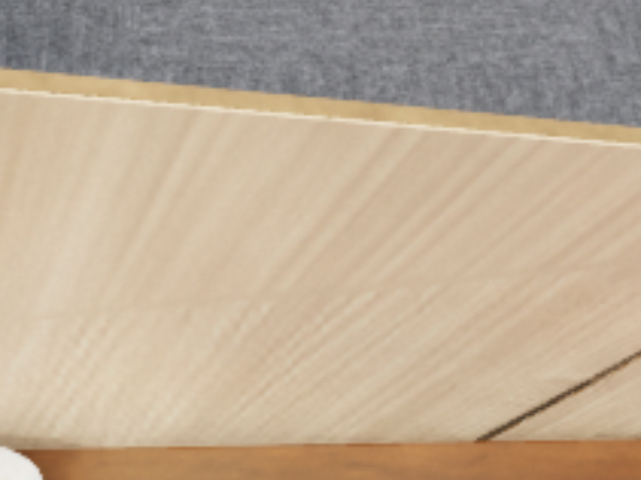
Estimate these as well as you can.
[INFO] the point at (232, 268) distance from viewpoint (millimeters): 229
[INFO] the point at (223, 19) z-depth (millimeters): 1339
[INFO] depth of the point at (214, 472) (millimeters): 341
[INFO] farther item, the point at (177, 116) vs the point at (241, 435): point at (241, 435)
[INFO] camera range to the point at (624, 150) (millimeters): 202
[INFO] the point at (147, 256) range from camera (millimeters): 220
